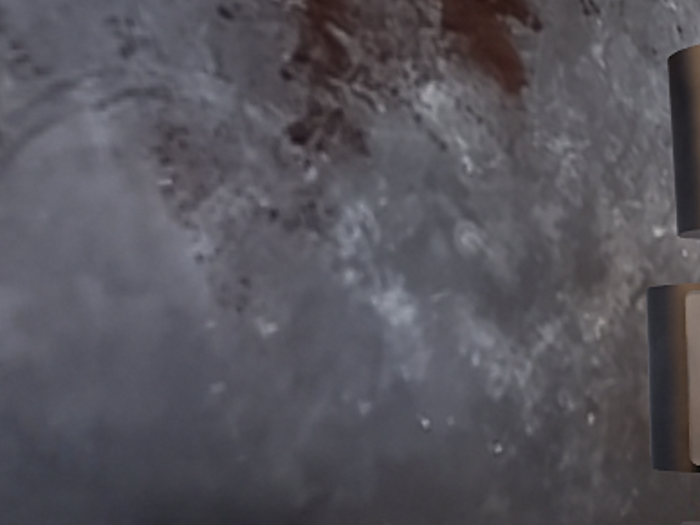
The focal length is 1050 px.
* **line length pixel column 652, row 192 to pixel column 13, row 338 (metres):** 0.155
* **farther from lens, pixel column 652, row 192 or pixel column 401, row 172:** pixel column 652, row 192
* **dist pixel column 401, row 172 to pixel column 244, row 224 (metres):** 0.038
* **closer: pixel column 244, row 224 or pixel column 433, row 42:** pixel column 244, row 224
* **pixel column 255, row 305 depth estimate (metres):** 0.176
* **which farther pixel column 484, row 437 or pixel column 13, row 338:** pixel column 484, row 437
